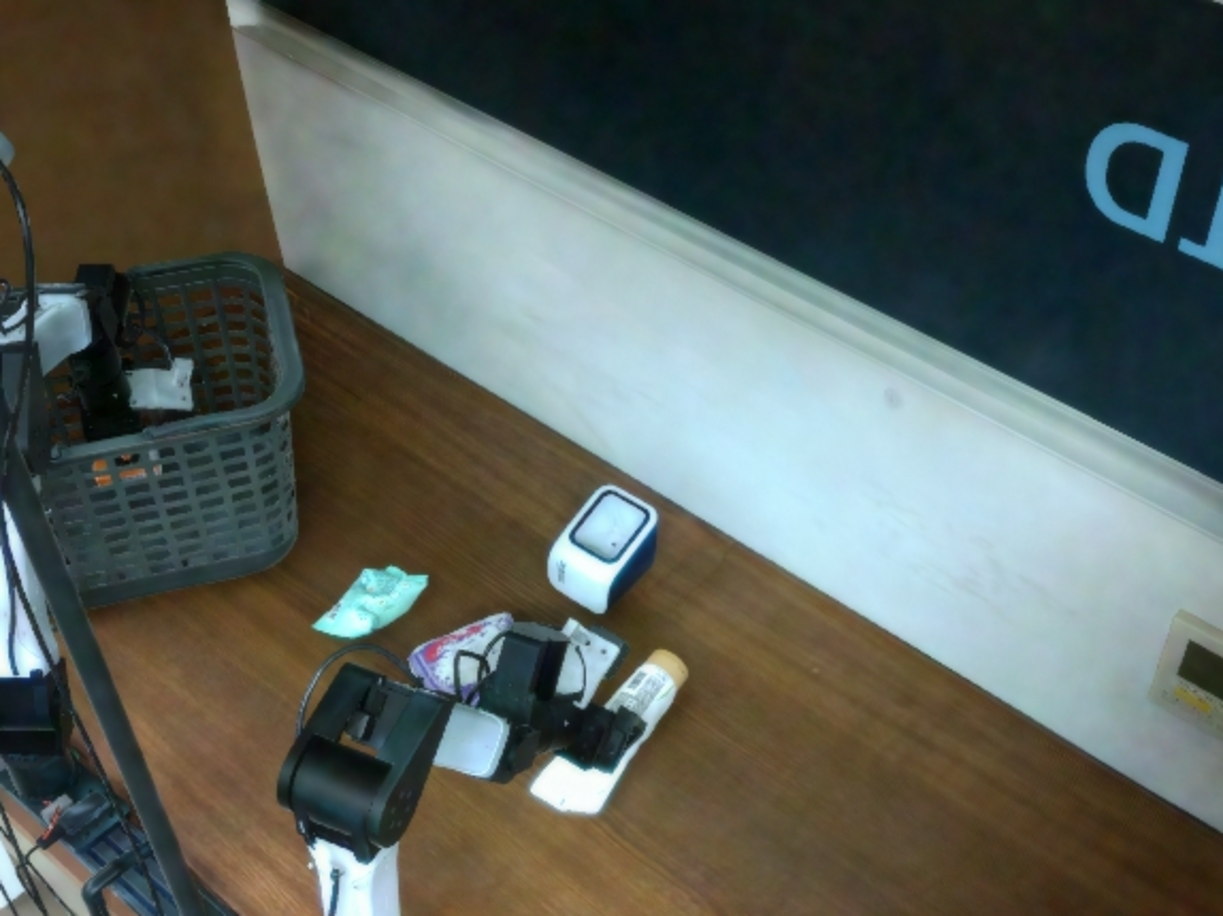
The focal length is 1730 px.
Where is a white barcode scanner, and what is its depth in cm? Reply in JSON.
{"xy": [601, 574], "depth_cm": 195.0}
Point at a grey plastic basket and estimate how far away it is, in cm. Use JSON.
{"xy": [116, 550], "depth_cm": 203.3}
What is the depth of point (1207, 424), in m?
1.528
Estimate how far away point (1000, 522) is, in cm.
172.8
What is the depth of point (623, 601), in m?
1.997
